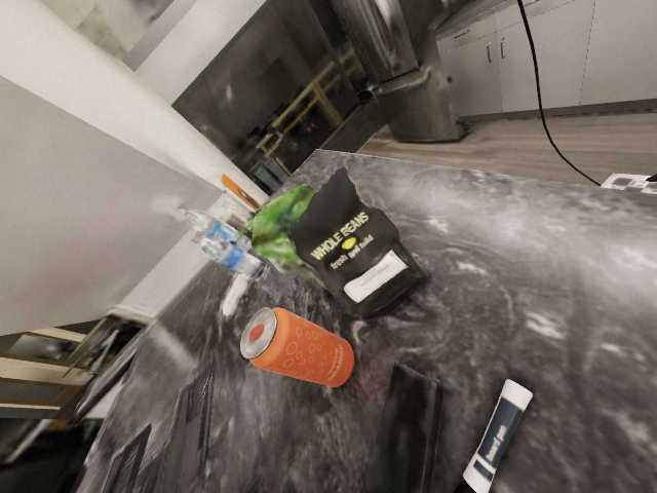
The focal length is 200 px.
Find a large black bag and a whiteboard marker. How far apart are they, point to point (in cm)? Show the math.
Large black bag: at (389, 274), depth ≈ 27.0 cm
Whiteboard marker: at (476, 476), depth ≈ 16.4 cm
Offset across the image ≈ 15.7 cm
Depth offset = 27.0 - 16.4 = 10.6 cm
Total distance = √(offset across the image² + depth offset²) = √(15.7² + 10.6²) = 18.9 cm
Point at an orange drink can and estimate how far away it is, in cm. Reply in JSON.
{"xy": [265, 343], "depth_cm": 20.4}
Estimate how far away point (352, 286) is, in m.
0.276
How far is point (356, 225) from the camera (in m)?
0.262
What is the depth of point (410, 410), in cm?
20.3
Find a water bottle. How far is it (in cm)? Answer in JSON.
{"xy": [221, 253], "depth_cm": 54.3}
